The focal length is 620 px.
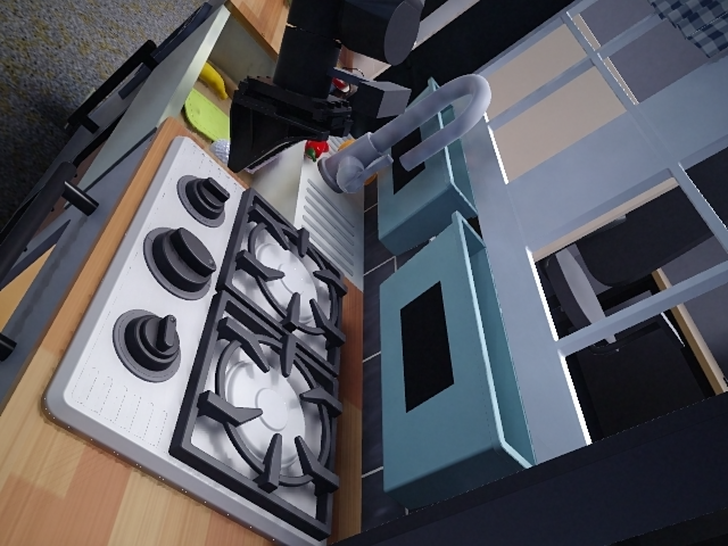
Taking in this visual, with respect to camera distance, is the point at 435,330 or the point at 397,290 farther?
the point at 397,290

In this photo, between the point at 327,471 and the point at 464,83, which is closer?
the point at 327,471

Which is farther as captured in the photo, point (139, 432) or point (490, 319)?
point (490, 319)

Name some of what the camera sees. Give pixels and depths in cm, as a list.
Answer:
- tap spout (399, 130): 72.4 cm
- knob (152, 352): 36.6 cm
- yellow toy (206, 74): 81.2 cm
- tap lever (356, 176): 71.5 cm

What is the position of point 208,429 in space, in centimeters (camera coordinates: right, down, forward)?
(-9.8, 9.8, 38.9)

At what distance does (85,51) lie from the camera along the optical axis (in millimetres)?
1396

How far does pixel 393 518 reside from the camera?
47.0cm

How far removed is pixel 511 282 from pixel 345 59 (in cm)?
68.8

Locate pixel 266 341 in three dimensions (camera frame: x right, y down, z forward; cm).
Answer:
(-7.2, 5.1, 45.9)

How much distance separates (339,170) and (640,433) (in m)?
0.503

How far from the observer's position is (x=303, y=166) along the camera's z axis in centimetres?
72.7

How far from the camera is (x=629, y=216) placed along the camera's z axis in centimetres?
210.3

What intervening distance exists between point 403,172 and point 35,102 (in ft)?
2.792

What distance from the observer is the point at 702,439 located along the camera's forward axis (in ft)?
0.955

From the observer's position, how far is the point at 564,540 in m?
0.356

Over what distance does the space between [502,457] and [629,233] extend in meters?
1.875

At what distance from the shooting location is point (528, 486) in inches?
12.54

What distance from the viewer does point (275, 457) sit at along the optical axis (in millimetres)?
398
